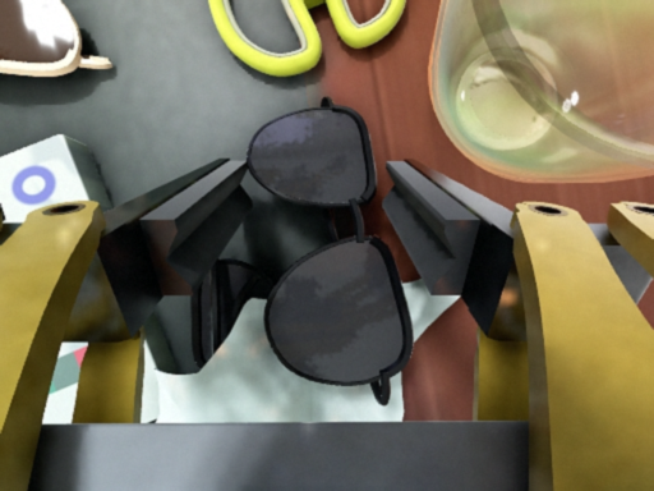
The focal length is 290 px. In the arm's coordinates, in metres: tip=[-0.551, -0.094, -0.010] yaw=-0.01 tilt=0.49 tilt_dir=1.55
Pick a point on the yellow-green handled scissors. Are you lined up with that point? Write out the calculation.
Yellow-green handled scissors: pixel (367, 30)
Going straight down, the gripper lands at: (318, 187)
Offset right in the picture: about 0.023 m
Offset up in the picture: about 0.071 m
Picture right, in the arm's axes = (cos(yaw), sin(yaw)) = (cos(-0.01), sin(-0.01)) = (1.000, -0.010)
Picture up, in the arm's axes = (-sin(yaw), cos(yaw)) = (0.010, 1.000)
Move = offset right * picture right + offset up * picture up = 0.023 * (1.000, -0.010) + 0.071 * (0.010, 1.000) = (0.024, 0.071) m
Target = tip + move = (-0.551, -0.094) + (0.024, 0.071) = (-0.527, -0.023) m
Length of the move = sqrt(0.024^2 + 0.071^2) = 0.075 m
Lined up (within 0.02 m)? 0.075 >= 0.02, so no
